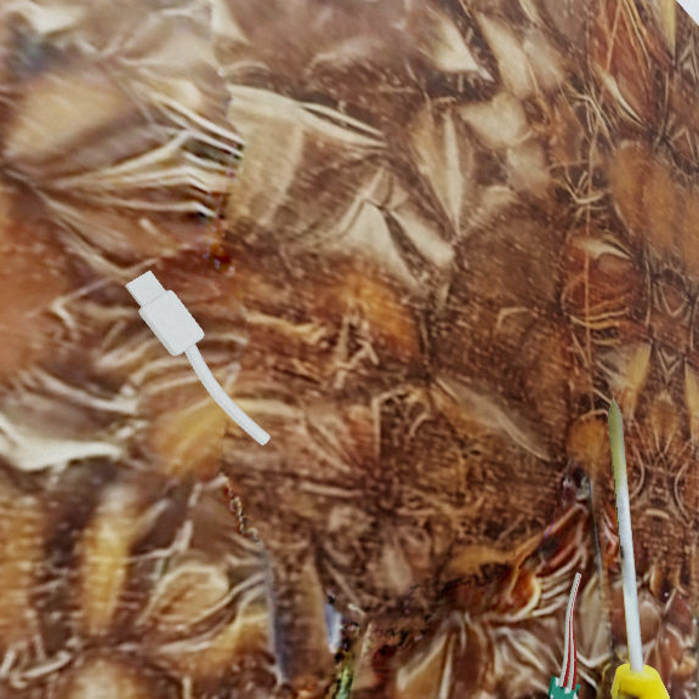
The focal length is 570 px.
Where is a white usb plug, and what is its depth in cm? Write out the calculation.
Location: (175, 337)
Endpoints: (137, 278), (264, 444)
Apparent span = √((264 − 137)² + (444 − 278)²) = 209 px
True span ≈ 5.1 cm
Depth = focal length × true span / apparent span = 570 × 5.1 / 209 = 13.9 cm
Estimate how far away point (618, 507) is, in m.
0.21
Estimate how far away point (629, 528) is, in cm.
21.3
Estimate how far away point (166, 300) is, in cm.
13.5
